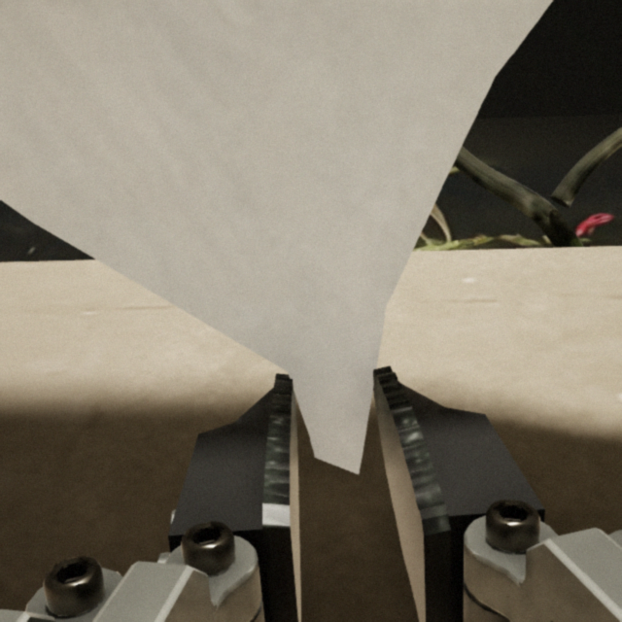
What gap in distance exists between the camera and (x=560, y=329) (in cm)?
22.2

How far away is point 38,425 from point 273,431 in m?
0.11

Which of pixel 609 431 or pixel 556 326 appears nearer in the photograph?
pixel 609 431

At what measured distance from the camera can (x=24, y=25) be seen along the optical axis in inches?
3.10

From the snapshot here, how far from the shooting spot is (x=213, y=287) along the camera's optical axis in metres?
0.11

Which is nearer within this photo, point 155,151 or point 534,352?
point 155,151

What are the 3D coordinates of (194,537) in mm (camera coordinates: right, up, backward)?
(-12, -24, -71)

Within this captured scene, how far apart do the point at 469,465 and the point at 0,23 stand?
0.08 metres

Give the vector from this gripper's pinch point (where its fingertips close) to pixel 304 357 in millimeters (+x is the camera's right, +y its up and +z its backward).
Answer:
(-6, 9, 14)

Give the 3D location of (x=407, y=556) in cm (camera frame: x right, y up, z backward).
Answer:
(1.3, -3.4, -9.5)

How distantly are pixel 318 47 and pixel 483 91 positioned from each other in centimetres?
3.2

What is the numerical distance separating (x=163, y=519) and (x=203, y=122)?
0.09m

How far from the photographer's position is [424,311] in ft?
0.77

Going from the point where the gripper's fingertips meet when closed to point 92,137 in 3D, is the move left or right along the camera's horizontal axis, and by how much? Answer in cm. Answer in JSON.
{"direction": "left", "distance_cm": 3.3}

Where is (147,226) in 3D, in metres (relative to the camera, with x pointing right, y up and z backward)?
(-0.025, 0.013, -0.103)

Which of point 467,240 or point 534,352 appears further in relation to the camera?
point 467,240

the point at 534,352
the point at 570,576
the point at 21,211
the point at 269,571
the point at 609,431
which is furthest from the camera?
the point at 534,352

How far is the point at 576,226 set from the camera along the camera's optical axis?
1802 mm

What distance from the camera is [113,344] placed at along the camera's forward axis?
22.1 cm

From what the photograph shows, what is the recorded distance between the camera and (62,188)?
0.315 ft

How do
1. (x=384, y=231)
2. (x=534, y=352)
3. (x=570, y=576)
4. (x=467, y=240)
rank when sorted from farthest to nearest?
(x=467, y=240)
(x=534, y=352)
(x=384, y=231)
(x=570, y=576)

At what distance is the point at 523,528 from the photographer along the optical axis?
69 mm

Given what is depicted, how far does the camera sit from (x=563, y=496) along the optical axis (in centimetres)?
15.6

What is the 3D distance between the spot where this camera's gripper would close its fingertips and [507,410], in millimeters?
67

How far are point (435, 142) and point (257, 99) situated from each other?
3.5 cm

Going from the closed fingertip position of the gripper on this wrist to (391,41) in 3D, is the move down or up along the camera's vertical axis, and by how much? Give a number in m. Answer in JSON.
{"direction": "up", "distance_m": 0.061}

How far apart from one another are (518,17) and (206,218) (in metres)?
0.07
